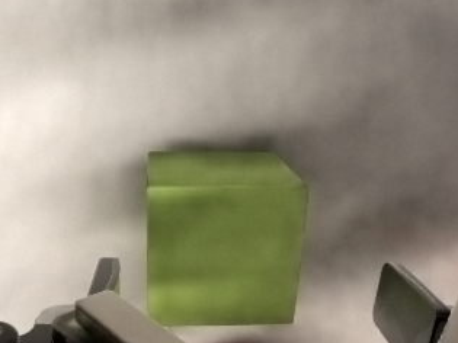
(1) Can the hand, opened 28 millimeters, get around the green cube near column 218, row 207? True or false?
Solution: false
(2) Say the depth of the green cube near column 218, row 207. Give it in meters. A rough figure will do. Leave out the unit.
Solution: 0.17
